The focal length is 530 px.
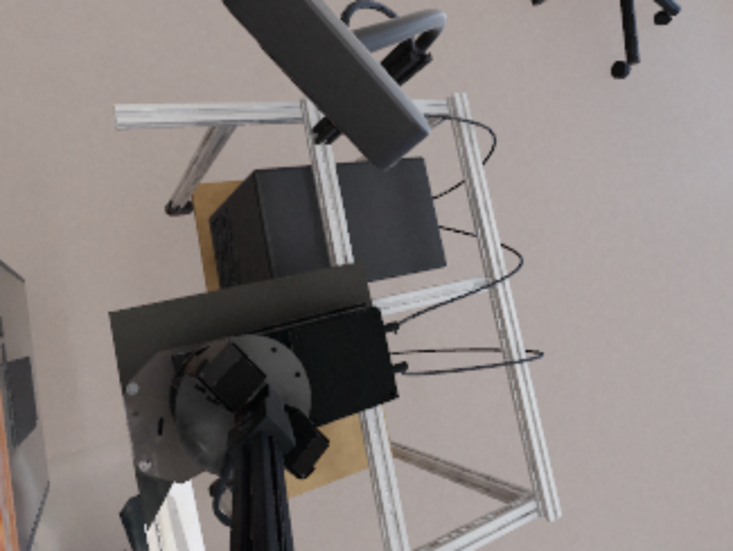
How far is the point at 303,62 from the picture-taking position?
0.179 meters

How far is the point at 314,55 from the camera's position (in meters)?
0.178

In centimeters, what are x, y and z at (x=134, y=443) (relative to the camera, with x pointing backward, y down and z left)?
(-46.4, 13.6, 19.6)

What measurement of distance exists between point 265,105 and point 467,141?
0.265m

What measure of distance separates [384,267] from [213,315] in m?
0.256

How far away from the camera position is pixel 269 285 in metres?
0.531

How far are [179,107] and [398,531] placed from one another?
497mm

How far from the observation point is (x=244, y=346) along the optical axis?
1.363 ft

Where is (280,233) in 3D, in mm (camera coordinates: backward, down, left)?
(-634, -56, 104)

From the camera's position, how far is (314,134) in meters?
0.580

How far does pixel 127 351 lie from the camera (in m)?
0.470

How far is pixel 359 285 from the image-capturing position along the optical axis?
0.575 m

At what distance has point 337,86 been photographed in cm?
18.2

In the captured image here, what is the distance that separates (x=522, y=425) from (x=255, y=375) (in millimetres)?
428

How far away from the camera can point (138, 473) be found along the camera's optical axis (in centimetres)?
46.7

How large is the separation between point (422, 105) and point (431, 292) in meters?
0.246

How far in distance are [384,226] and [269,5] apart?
1.745 feet

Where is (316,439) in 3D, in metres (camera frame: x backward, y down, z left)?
(-0.387, 0.110, 0.036)
